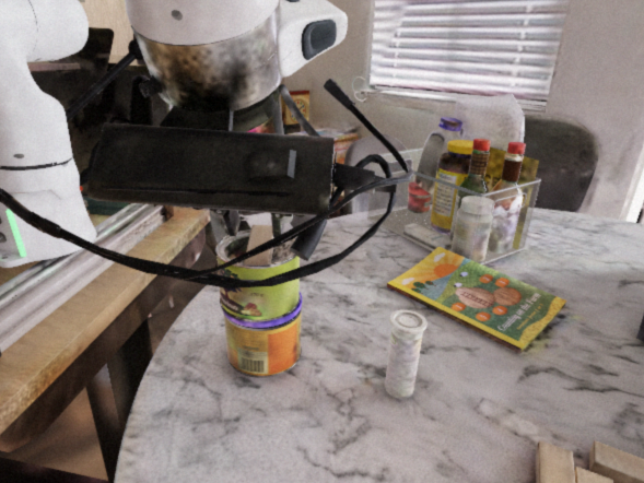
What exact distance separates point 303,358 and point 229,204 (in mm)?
298

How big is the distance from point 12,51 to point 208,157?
0.477 meters

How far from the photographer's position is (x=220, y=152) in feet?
0.772

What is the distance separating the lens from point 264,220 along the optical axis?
5.089 ft

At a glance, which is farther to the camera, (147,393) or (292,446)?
(147,393)

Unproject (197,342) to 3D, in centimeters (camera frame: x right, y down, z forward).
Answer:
(-14.8, 11.9, 51.0)

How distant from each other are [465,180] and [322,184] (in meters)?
0.543

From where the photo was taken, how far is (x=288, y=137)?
0.792 feet

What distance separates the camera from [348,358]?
49.6cm

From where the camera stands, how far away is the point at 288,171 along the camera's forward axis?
22.7cm

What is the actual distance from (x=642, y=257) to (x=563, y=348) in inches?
13.64

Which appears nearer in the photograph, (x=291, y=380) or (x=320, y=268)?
(x=320, y=268)

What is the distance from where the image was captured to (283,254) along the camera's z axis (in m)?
0.458

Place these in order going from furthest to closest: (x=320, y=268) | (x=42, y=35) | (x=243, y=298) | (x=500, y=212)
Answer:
(x=500, y=212) → (x=42, y=35) → (x=243, y=298) → (x=320, y=268)

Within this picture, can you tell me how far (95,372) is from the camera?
2.022ft

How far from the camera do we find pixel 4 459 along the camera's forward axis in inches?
42.29

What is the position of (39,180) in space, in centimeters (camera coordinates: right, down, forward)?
(-41.1, -8.8, 60.4)
